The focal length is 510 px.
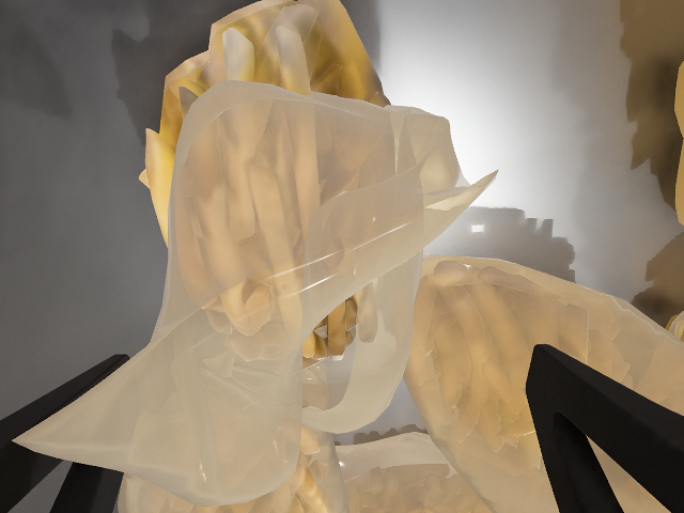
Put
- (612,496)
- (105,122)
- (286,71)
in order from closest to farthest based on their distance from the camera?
(612,496), (286,71), (105,122)

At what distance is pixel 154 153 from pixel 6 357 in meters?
0.131

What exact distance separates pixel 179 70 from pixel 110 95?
0.95 inches

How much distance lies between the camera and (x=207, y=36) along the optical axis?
0.143m

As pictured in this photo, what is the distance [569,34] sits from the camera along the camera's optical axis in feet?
0.513

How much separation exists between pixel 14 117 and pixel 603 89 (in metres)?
0.184

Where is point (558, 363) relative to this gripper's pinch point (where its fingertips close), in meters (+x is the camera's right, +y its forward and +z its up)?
(0.045, -0.015, 0.005)

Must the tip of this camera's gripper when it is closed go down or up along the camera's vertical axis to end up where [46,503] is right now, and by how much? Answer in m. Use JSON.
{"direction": "down", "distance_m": 0.100}

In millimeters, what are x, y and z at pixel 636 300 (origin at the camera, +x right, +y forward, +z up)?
(133, 230, -20)

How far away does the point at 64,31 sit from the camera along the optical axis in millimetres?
137

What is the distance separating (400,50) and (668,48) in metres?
0.088

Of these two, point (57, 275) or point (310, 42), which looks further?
point (57, 275)

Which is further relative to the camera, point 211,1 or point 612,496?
point 211,1

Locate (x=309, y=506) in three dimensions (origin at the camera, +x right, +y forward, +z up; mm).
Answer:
(-14, 223, -109)

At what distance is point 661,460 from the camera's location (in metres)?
0.071

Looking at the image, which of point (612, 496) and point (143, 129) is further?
point (143, 129)

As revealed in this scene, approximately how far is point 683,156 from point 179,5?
6.88 inches

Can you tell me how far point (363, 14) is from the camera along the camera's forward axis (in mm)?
145

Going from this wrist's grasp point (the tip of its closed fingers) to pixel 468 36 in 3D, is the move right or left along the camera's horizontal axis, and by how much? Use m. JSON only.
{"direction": "right", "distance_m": 0.040}

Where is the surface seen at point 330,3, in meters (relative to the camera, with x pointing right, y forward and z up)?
(-0.003, 0.121, 0.060)

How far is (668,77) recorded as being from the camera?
0.169 m

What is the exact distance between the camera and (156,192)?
0.127 meters

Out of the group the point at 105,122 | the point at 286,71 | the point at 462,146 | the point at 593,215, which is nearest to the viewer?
the point at 286,71

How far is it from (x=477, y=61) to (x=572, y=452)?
0.375 ft

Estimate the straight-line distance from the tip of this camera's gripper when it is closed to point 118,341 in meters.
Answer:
0.124

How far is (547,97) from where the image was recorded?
0.167 m

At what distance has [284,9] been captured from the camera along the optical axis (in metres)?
0.120
